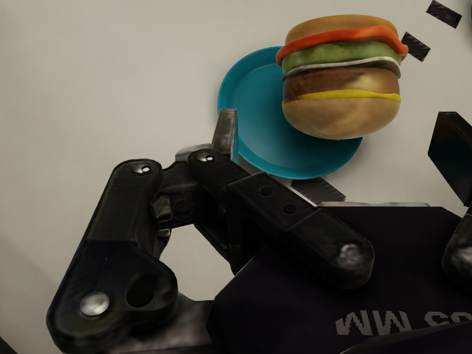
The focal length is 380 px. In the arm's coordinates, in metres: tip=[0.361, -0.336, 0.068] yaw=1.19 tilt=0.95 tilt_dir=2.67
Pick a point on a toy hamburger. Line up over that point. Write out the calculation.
Toy hamburger: at (360, 75)
Where the gripper would land: (296, 173)
Gap right in the image ≈ 0.021 m
Gap up in the image ≈ 0.031 m
Image right, in the arm's axes = (cos(yaw), sin(yaw)) = (cos(1.19), sin(1.19)) = (0.372, 0.928)
Image up, in the arm's axes = (-sin(yaw), cos(yaw)) = (-0.928, 0.372)
Move = gap right × image right + gap up × image up = 0.021 × (0.372, 0.928) + 0.031 × (-0.928, 0.372) = (-0.021, 0.031) m
New position = tip + move = (0.361, -0.336) + (-0.021, 0.031) = (0.340, -0.305) m
Length of the move = √((-0.021)² + 0.031²) = 0.037 m
Already lined up (within 0.02 m)? 0.037 ≥ 0.02, so no
